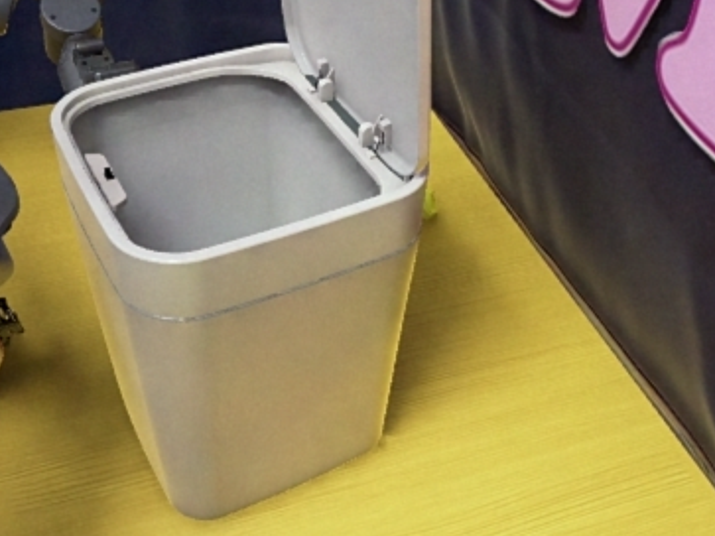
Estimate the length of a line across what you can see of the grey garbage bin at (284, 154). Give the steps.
Real size ≈ 24.3 cm
Opposite edges: (59, 160), (429, 160)
Size in pixels = 429 − 59 = 370 px
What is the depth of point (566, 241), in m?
0.909
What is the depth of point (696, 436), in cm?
81.9
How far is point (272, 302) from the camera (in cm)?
57.9
